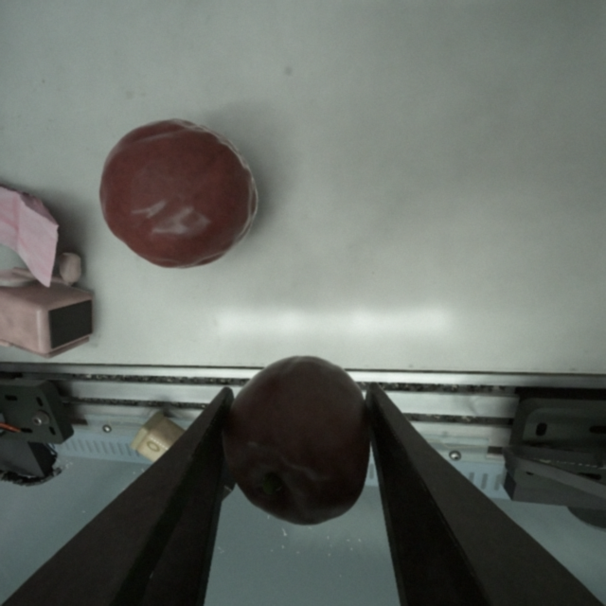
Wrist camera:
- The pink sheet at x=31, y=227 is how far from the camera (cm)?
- 16.8 cm from the camera.
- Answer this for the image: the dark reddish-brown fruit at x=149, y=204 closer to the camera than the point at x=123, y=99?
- Yes.
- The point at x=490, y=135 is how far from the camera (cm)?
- Approximately 13.7 cm.
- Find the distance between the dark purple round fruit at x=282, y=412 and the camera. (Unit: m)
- The camera is 0.070 m from the dark purple round fruit at x=282, y=412.
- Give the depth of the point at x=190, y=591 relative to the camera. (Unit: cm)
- About 6.5 cm from the camera.
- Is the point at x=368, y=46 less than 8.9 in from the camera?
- Yes.
